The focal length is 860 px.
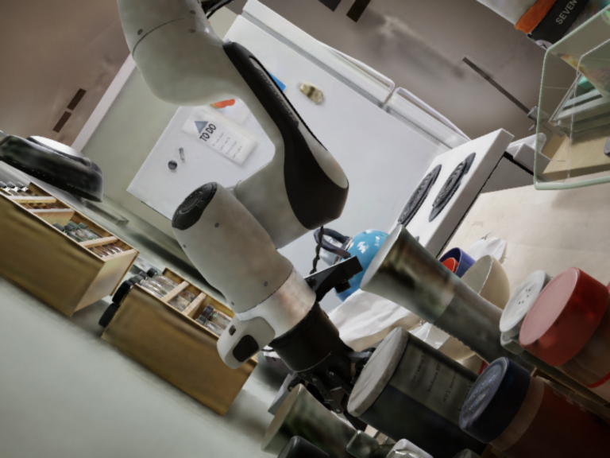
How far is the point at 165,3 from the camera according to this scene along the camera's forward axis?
107.4 centimetres

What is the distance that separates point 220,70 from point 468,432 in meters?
0.617

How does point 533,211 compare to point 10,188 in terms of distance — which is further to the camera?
point 10,188

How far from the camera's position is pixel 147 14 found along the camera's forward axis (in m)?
1.072

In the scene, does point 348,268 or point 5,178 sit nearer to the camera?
point 348,268

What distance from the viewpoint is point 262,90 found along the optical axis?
1.020 metres

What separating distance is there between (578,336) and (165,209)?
2.357 metres

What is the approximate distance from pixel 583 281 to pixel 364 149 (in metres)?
2.308

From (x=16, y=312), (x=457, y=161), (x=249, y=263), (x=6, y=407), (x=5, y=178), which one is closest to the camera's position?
(x=6, y=407)

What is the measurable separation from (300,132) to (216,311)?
0.664 m

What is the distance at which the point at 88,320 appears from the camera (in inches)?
54.81

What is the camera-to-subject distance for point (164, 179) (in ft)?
9.062

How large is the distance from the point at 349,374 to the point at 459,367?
0.302m

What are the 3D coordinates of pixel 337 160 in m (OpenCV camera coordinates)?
(0.107, -0.222, 2.782)

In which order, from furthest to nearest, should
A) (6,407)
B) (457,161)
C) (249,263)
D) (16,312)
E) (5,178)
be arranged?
(5,178)
(457,161)
(16,312)
(249,263)
(6,407)

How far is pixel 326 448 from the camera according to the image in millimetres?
703

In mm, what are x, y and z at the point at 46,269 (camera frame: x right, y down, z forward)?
(-395, 61, 1314)

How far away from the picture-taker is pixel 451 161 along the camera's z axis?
7.274ft

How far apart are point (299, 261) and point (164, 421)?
5.504 feet

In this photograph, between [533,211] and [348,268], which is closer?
[348,268]

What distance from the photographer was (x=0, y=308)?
3.742ft

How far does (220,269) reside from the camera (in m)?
0.939

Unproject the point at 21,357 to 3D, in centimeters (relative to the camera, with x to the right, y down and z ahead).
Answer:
(-33.0, 15.0, 100.2)
